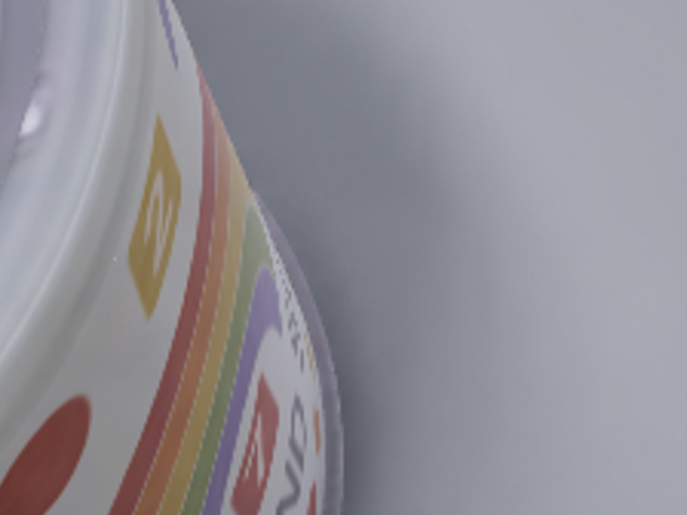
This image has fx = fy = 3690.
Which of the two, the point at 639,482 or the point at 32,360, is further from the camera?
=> The point at 639,482
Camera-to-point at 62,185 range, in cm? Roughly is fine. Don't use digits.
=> Forty-four centimetres
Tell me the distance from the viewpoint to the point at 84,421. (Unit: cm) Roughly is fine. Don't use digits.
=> Forty-eight centimetres
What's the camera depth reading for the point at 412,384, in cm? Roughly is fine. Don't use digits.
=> Sixty-five centimetres
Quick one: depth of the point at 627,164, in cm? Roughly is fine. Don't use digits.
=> Sixty-six centimetres
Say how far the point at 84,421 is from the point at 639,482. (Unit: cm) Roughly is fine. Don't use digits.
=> Eighteen centimetres
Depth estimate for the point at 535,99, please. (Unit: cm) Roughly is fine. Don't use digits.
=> Sixty-six centimetres
